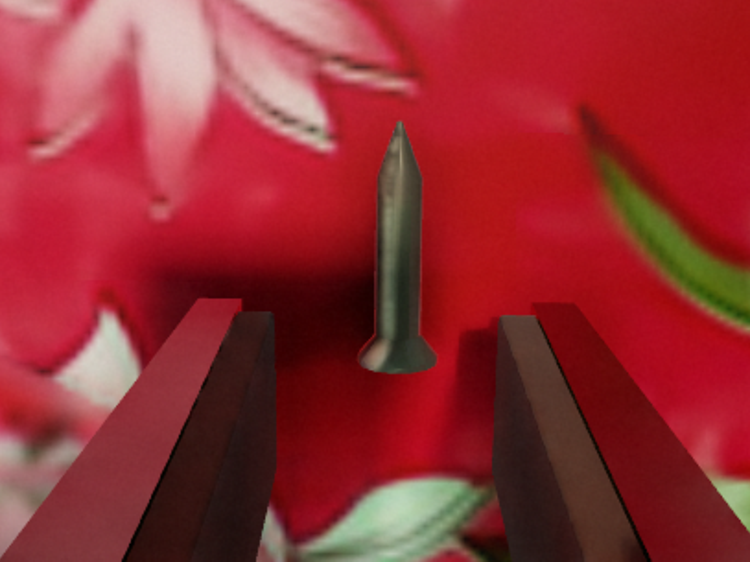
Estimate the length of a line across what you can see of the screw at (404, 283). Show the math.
True span ≈ 2.1 cm
Edges: (396, 373), (417, 162)
Span in the image = √((417 - 396)² + (373 - 162)²) = 212 px
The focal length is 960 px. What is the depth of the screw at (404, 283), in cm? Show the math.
Distance from the camera = focal length · true span / span in the image = 960 · 2.1 / 212 = 9.5 cm
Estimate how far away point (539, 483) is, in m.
0.060
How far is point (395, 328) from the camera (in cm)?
9.4
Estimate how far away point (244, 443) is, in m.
0.065
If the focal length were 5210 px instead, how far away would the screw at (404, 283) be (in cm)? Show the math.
Distance from the camera = focal length · true span / span in the image = 5210 · 2.1 / 212 = 51.6 cm
